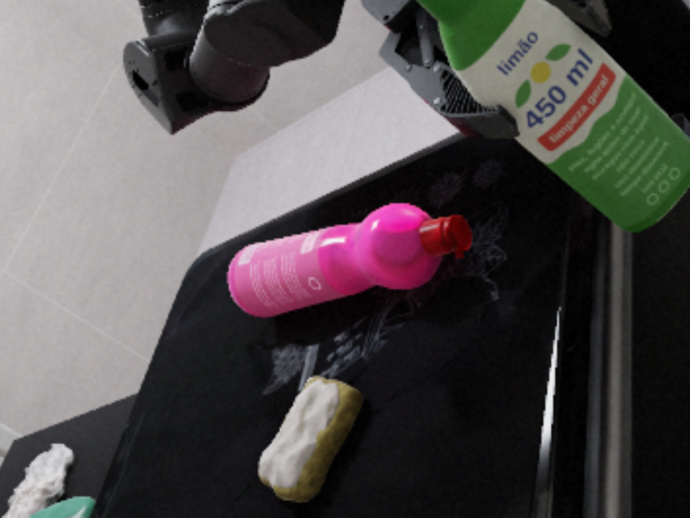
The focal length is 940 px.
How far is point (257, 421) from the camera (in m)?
0.819
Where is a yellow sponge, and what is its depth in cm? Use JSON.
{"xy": [305, 434], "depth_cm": 71.6}
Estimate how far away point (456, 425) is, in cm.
64.9
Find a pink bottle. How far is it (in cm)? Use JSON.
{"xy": [411, 245], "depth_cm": 73.0}
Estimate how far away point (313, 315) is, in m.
0.858
